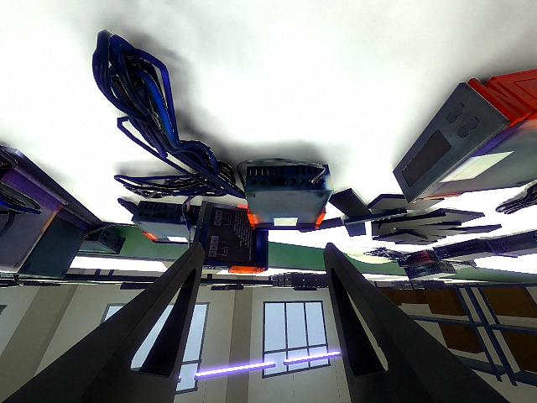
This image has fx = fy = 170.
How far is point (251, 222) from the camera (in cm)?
18.8
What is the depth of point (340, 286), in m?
0.098
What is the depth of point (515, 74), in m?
0.083
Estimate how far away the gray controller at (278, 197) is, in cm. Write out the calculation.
Actual size ≈ 7.1 cm
Edges: (246, 198), (330, 197)
Apparent size = √((330 - 246)² + (198 - 197)²) = 84 px
Depth = focal length × actual size / apparent size = 170 × 7.1 / 84 = 14.4 cm
